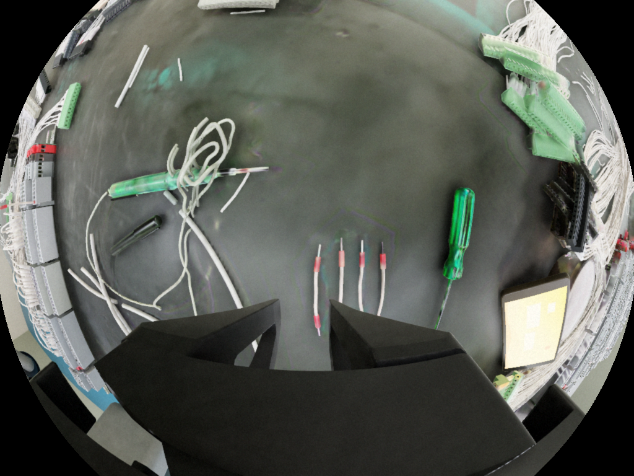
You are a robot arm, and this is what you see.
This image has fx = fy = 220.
viewer distance to the green cylinder seen at (138, 184): 4.9 inches
the phone seen at (542, 331)/the white harnesses seen at (549, 142) closer to camera: the white harnesses
the black marker pen seen at (153, 225) depth estimate: 5.3 inches
distance camera to the short jumper wire seen at (317, 258): 5.8 inches
